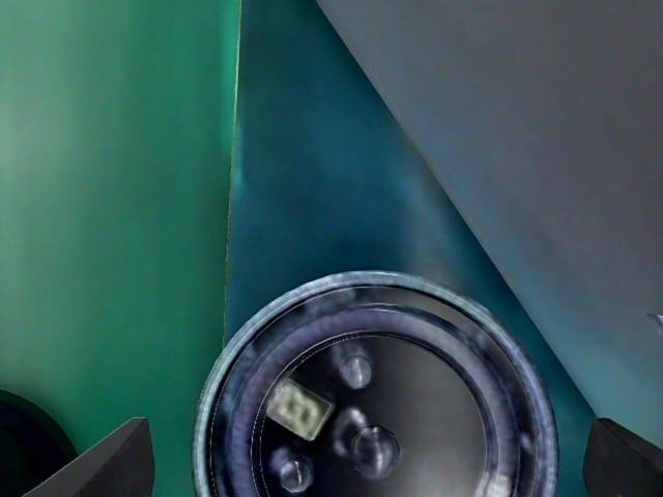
**Question:** depth from camera for pixel 224,114
Answer in centimetres. Return JSON.
**Answer:** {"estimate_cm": 21.2}

**Question:** Which is at less depth: pixel 152,412 or pixel 12,488? Return JSON.
**Answer:** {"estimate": "pixel 12,488"}

**Question:** Given pixel 566,156 and pixel 474,293, return the one closer to the camera. Return JSON.
**Answer:** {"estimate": "pixel 566,156"}

**Question:** Can you tell how far pixel 112,340 is from the camera in centimetres? Return JSON.
**Answer:** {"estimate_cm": 21.0}

**Question:** Using depth, how far is pixel 224,114 from pixel 576,366 in centimetres? Return JSON.
**Answer:** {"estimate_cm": 12.7}

**Question:** is pixel 576,366 further away than 9 cm from cam
Return JSON.
**Answer:** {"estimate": true}

